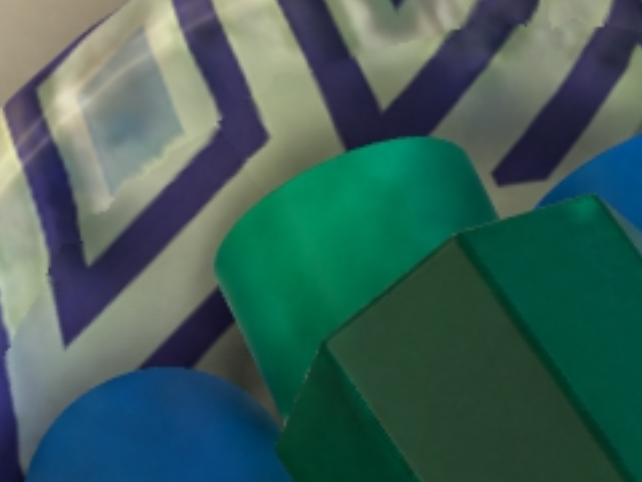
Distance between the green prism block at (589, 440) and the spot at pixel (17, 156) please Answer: 9.4 cm
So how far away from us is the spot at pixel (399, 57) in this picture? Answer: 64.9 cm
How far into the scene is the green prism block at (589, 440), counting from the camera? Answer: 57.2 cm
